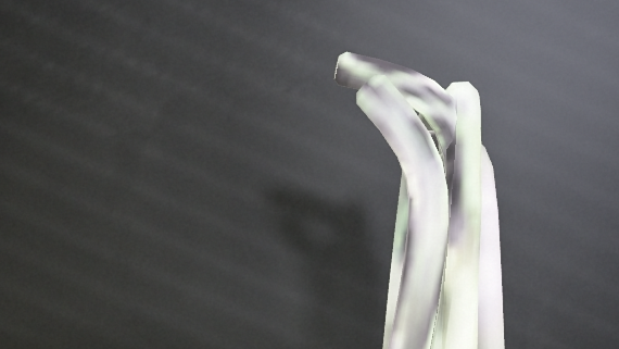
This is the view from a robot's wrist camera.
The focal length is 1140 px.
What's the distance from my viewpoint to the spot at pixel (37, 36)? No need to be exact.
It's 18 centimetres away.
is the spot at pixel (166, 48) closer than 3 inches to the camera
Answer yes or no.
no
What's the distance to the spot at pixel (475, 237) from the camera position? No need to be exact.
Maybe 11 centimetres.
